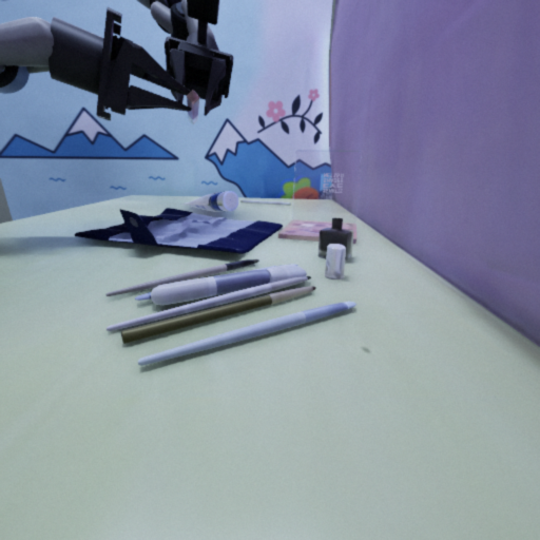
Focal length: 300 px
Estimate how far from the lens the spot at pixel (179,235) is. In mm, please. Just the number.
398
depth of the olive brush @ (162,326)
In mm, please. Just the number.
176
What is the distance between the camera and the thin brush @ (278,285)? In mm, please. Just the number.
239
Verify: the spot at pixel (224,268) has smaller depth from the camera than the spot at pixel (201,240). Return a boolean.
True
Who's farther from the camera here, the spot at pixel (263,330) or the spot at pixel (77,45)?
spot at pixel (77,45)
